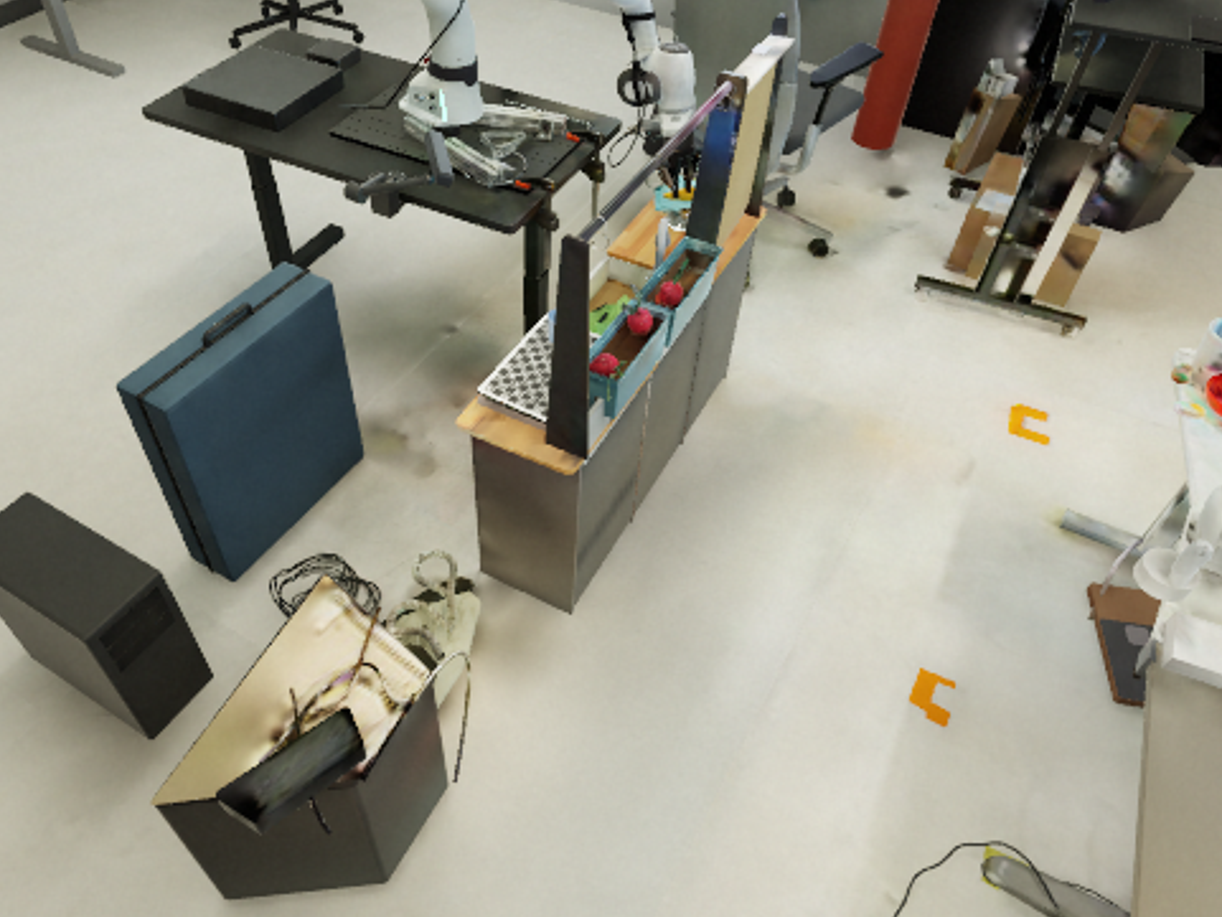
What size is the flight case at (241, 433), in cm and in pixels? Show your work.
True span ≈ 55.4 cm
Edges: (163, 491), (345, 358)
Span in the image = √((345 - 163)² + (491 - 358)²) = 225 px
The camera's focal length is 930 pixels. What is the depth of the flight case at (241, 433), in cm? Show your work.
Distance from the camera = focal length · true span / span in the image = 930 · 55.4 / 225 = 229.0 cm
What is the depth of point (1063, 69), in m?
2.635
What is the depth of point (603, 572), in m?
2.430
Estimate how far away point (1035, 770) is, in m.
2.072
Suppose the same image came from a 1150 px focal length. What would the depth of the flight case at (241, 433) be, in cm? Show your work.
Distance from the camera = focal length · true span / span in the image = 1150 · 55.4 / 225 = 283.2 cm
